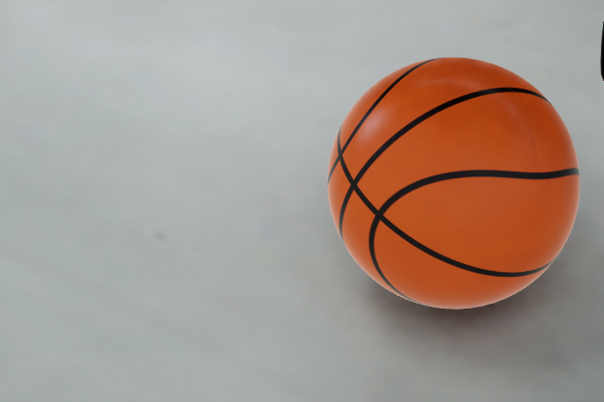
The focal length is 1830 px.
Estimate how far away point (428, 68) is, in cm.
42.8
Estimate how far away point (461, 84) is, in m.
0.420
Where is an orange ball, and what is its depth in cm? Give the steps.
Pixel: (472, 216)
Opposite edges: (364, 93), (543, 272)
Size in pixels = √((543 − 364)² + (272 − 93)²) = 253 px
Real size ≈ 5.8 cm
Distance = focal length × real size / size in pixels = 1830 × 5.8 / 253 = 42.0 cm
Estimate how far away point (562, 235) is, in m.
0.423
